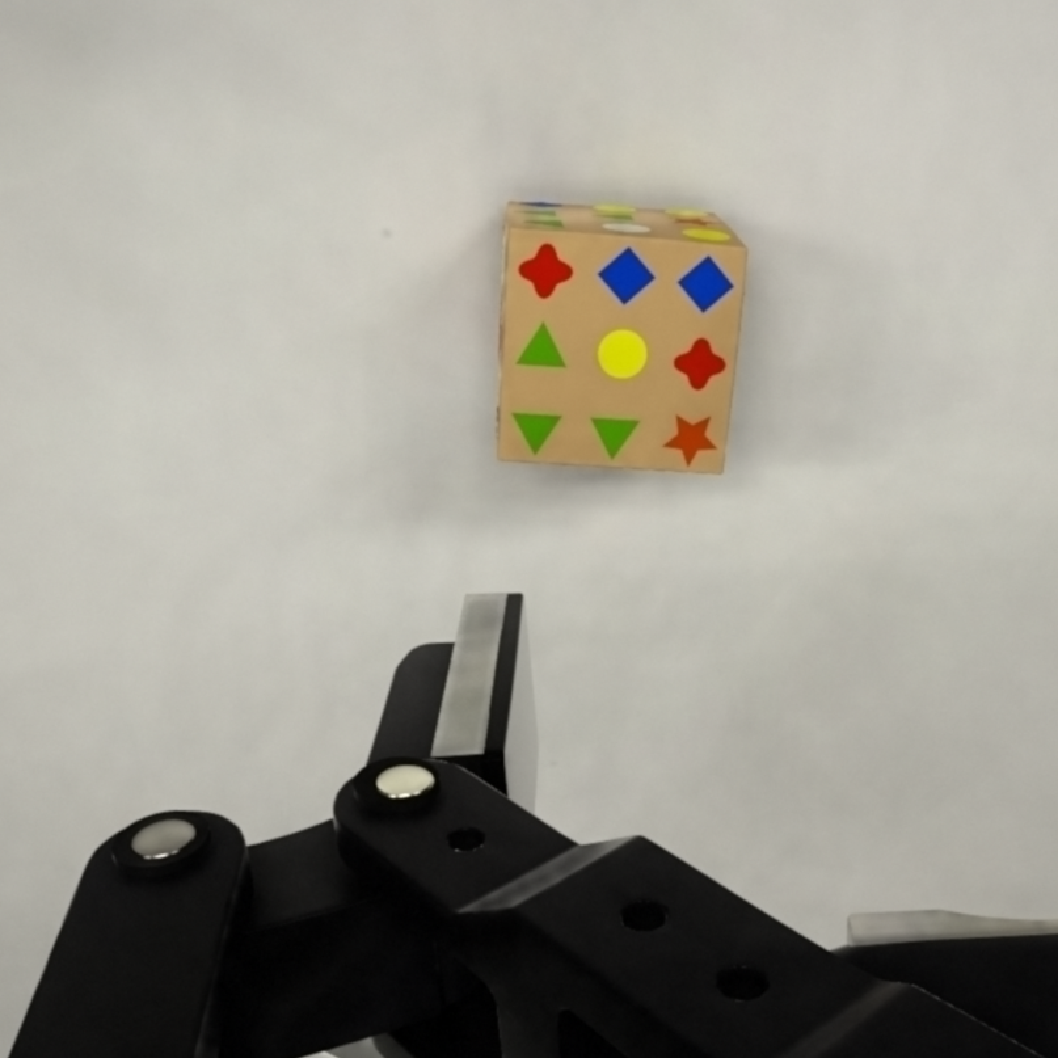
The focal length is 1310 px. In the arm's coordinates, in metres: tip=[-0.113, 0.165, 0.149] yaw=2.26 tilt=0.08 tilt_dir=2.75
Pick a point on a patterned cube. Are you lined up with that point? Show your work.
Patterned cube: at (620, 286)
Spot straight below the gripper: (707, 363)
Offset right in the picture ≈ -0.020 m
Offset up in the picture ≈ 0.019 m
Picture right, in the arm's axes = (cos(yaw), sin(yaw)) = (cos(2.26), sin(2.26)) = (-0.636, 0.772)
Picture up, in the arm's axes = (-sin(yaw), cos(yaw)) = (-0.772, -0.636)
Move = offset right × picture right + offset up × picture up = -0.020 × (-0.636, 0.772) + 0.019 × (-0.772, -0.636) = (-0.002, -0.028) m
New position = tip + move = (-0.113, 0.165) + (-0.002, -0.028) = (-0.115, 0.137) m
Distance to move = √((-0.002)² + (-0.028)²) = 0.028 m
Lined up (within 0.02 m)? 0.028 ≥ 0.02, so no
